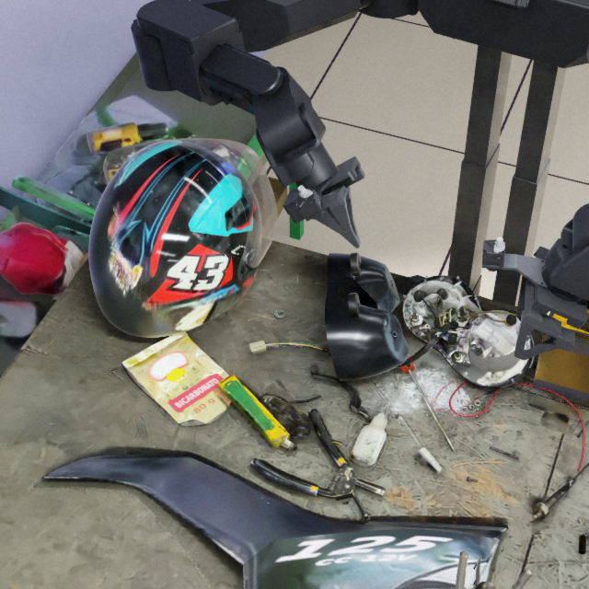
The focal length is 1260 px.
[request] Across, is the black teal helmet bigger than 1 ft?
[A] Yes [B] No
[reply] [B] No
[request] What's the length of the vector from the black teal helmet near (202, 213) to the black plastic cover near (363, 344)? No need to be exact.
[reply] 1 ft
